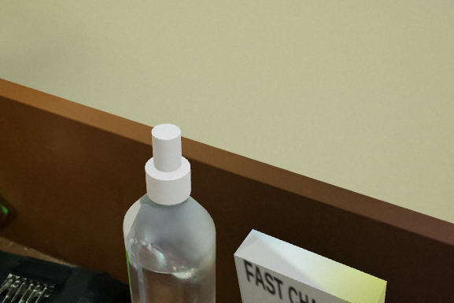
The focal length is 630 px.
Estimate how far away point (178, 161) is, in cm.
35.3
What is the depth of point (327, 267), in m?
0.354
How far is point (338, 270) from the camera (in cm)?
35.3
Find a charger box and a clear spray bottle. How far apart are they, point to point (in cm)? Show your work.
Charger box: pixel (297, 301), depth: about 36.0 cm
Clear spray bottle: pixel (176, 238), depth: about 36.7 cm
Offset across the image: about 7.9 cm
Depth offset = 36.7 - 36.0 = 0.7 cm
Total distance = sqrt(offset across the image^2 + depth offset^2) = sqrt(7.9^2 + 0.7^2) = 7.9 cm
